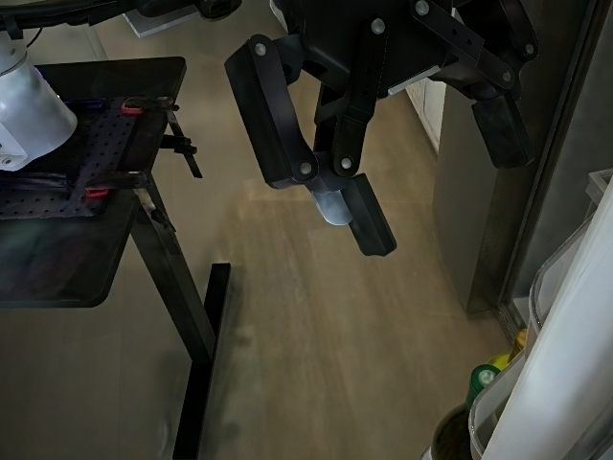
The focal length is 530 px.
Along the viewing direction, how far away is the surface at (126, 219)? In m, please. Leave out the unit.
0.82
The surface at (560, 420) or the surface at (603, 135), farther from camera?
surface at (603, 135)
Could you check which is nearer to the camera, the surface at (345, 243) or the surface at (228, 166)?
surface at (345, 243)
What's the camera's distance to the surface at (170, 448)? In m, please. Leave out the unit.
1.40
Check whether the distance from the camera to the surface at (190, 301) exceeds 0.8 m.
yes
Estimate the distance that separates the surface at (190, 301) and the surface at (345, 243). In m, please. Leave out the unit.
0.68
